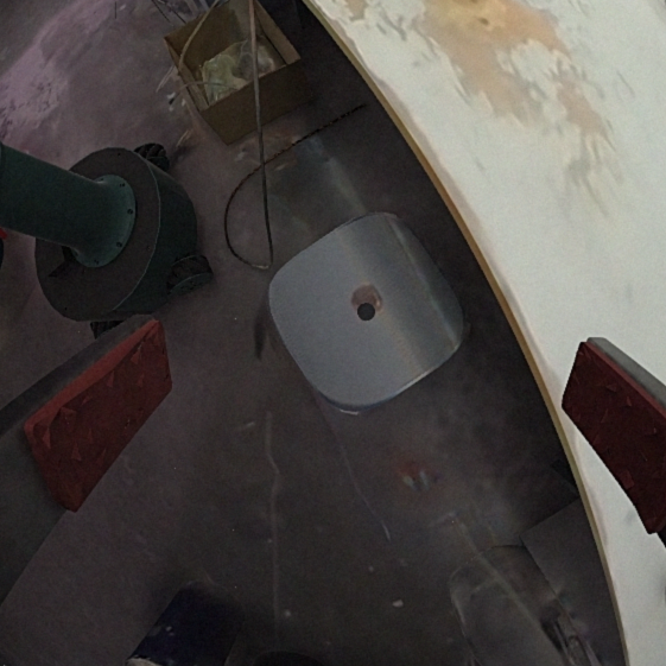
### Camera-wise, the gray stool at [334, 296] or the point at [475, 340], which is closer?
the gray stool at [334, 296]

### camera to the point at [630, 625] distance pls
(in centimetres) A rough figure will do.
24 centimetres

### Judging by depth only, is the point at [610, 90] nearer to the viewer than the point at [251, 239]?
yes

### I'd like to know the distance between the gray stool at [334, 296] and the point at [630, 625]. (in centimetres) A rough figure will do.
63 centimetres

